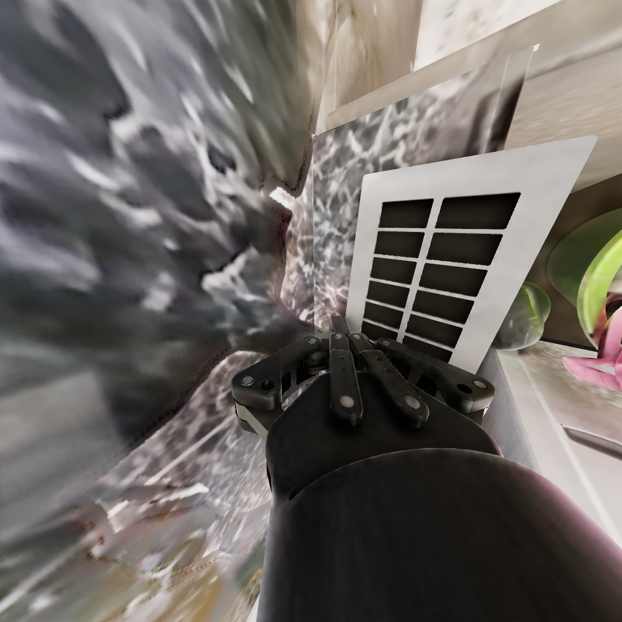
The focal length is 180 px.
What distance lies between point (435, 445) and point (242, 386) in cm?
7.5

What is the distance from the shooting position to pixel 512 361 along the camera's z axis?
0.55 metres

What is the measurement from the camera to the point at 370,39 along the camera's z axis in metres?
0.15

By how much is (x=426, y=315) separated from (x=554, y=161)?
0.270 ft

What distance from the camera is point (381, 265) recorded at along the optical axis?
133mm

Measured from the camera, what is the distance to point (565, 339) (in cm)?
66.1

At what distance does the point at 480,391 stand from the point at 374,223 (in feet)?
0.37

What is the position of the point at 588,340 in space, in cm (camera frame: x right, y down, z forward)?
(97.3, 10.3, 63.0)

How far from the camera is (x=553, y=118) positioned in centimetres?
12.8

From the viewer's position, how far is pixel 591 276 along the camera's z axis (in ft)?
1.09

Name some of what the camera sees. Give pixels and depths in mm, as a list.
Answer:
- slatted rectangular box [457,256]: 103 mm

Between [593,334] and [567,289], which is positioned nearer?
[593,334]

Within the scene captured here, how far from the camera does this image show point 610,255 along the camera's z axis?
0.31 metres

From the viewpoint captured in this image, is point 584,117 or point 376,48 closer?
point 584,117

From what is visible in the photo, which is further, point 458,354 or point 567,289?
point 567,289

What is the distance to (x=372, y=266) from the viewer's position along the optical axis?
5.40 inches

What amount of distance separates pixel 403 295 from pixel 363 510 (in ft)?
0.40

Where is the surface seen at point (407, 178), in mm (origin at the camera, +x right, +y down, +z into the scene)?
(57, -78, 106)
